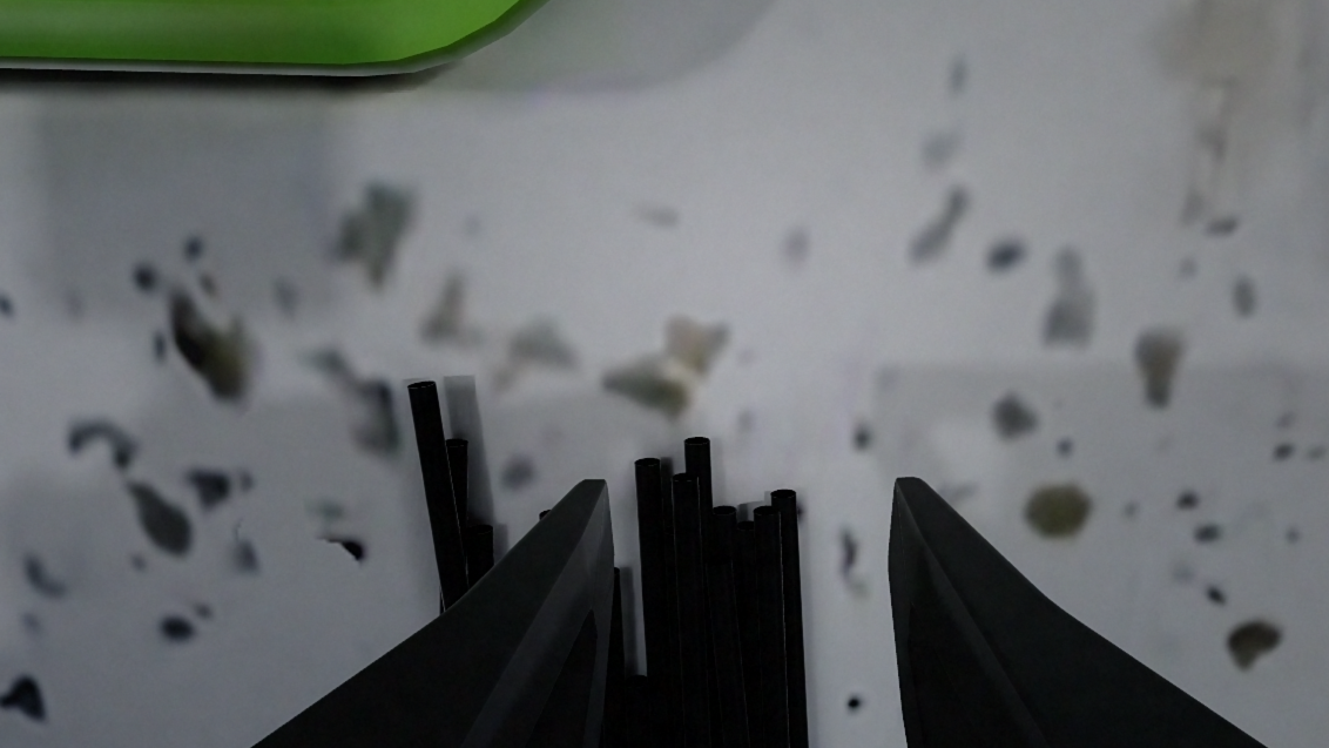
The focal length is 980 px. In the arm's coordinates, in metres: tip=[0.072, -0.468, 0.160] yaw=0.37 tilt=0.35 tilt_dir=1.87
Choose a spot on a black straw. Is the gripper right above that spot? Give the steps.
Black straw: pixel (456, 575)
Where the gripper would land: (739, 383)
Offset right in the picture ≈ -0.050 m
Offset up in the picture ≈ -0.032 m
Picture right, in the arm's axes = (cos(yaw), sin(yaw)) = (cos(0.37), sin(0.37)) = (0.932, 0.362)
Picture up, in the arm's axes = (-sin(yaw), cos(yaw)) = (-0.362, 0.932)
Move = offset right × picture right + offset up × picture up = -0.050 × (0.932, 0.362) + (-0.032) × (-0.362, 0.932) = (-0.035, -0.048) m
Target = tip + move = (0.072, -0.468) + (-0.035, -0.048) = (0.037, -0.516) m
Distance to move = √((-0.035)² + (-0.048)²) = 0.059 m
Lined up (within 0.02 m)? 0.059 ≥ 0.02, so no
